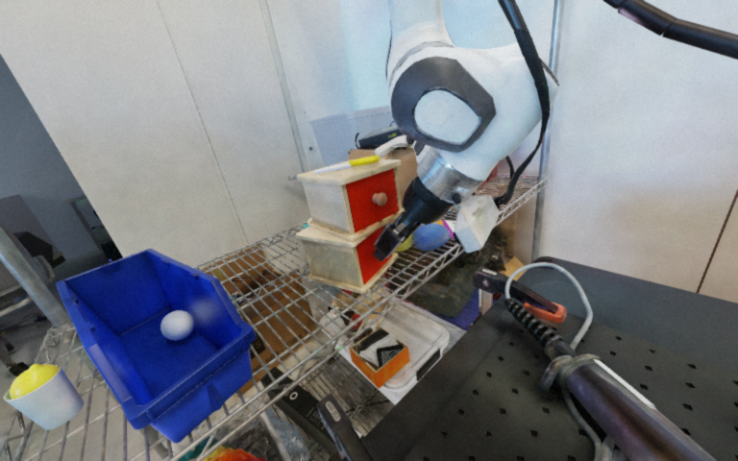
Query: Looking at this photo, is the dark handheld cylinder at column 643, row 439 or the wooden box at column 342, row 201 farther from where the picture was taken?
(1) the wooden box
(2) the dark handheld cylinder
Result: (1)
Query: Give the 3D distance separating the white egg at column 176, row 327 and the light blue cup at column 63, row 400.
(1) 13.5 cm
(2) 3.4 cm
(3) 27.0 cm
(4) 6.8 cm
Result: (1)
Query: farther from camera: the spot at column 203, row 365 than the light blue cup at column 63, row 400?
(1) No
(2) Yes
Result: (1)
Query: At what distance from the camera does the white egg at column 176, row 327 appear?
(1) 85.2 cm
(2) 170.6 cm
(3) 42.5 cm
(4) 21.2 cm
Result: (3)
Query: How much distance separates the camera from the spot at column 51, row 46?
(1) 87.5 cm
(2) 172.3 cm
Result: (1)
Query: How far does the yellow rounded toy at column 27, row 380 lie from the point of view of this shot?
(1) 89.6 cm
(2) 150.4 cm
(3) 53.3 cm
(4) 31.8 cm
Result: (4)
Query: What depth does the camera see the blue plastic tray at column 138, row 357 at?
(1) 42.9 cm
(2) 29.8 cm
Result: (1)
